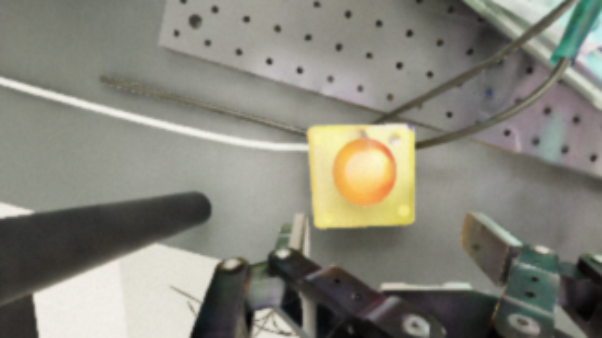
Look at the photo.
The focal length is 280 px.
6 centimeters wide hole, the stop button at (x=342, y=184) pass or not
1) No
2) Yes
1
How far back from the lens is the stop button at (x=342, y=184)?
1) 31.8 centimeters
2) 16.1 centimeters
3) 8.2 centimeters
2
